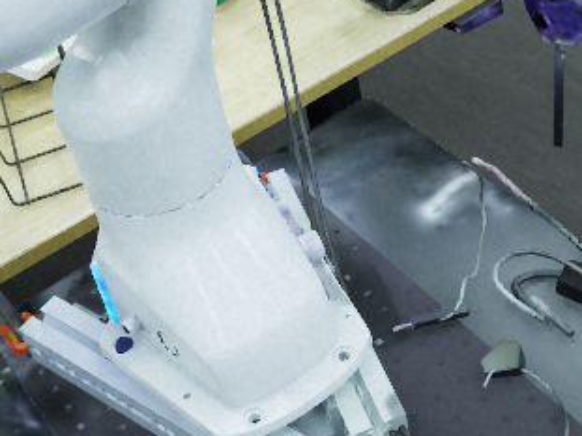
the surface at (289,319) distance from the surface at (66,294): 329 millimeters.
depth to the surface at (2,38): 628 millimeters.
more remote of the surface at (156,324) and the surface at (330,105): The surface at (330,105).
